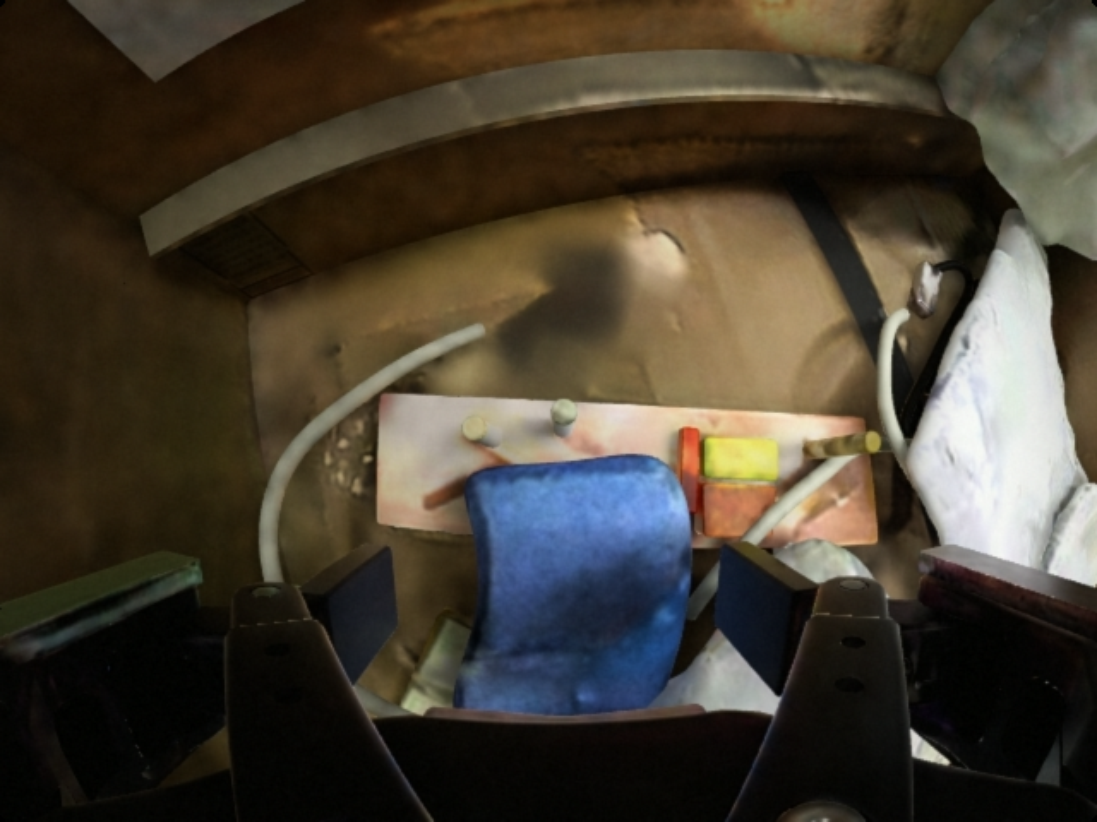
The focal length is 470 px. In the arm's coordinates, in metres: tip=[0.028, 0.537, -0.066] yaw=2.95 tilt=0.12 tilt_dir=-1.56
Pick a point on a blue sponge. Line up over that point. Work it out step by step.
Blue sponge: pixel (547, 560)
Where the gripper would land: (557, 564)
Error right in the picture ≈ -0.003 m
Error up in the picture ≈ 0.000 m
Picture right, in the arm's axes = (cos(yaw), sin(yaw)) = (cos(2.95), sin(2.95)) = (-0.982, 0.190)
Picture up, in the arm's axes = (-sin(yaw), cos(yaw)) = (-0.190, -0.982)
Move = error right × picture right + error up × picture up = -0.003 × (-0.982, 0.190) + 0.000 × (-0.190, -0.982) = (0.003, -0.001) m
Goal = tip + move = (0.028, 0.537) + (0.003, -0.001) = (0.031, 0.536) m
Distance to move = √(0.003² + (-0.001)²) = 0.003 m
Lined up before the move (within 0.02 m)? 0.003 < 0.02, so yes
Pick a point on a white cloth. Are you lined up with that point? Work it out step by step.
White cloth: pixel (1010, 439)
Where the gripper would land: (557, 564)
Error right in the picture ≈ 0.187 m
Error up in the picture ≈ 0.031 m
Picture right, in the arm's axes = (cos(yaw), sin(yaw)) = (cos(2.95), sin(2.95)) = (-0.982, 0.190)
Picture up, in the arm's axes = (-sin(yaw), cos(yaw)) = (-0.190, -0.982)
Move = error right × picture right + error up × picture up = 0.187 × (-0.982, 0.190) + 0.031 × (-0.190, -0.982) = (-0.190, 0.005) m
Goal = tip + move = (0.028, 0.537) + (-0.190, 0.005) = (-0.162, 0.542) m
Distance to move = √((-0.190)² + 0.005²) = 0.190 m
Lined up (within 0.02 m)? 0.190 ≥ 0.02, so no
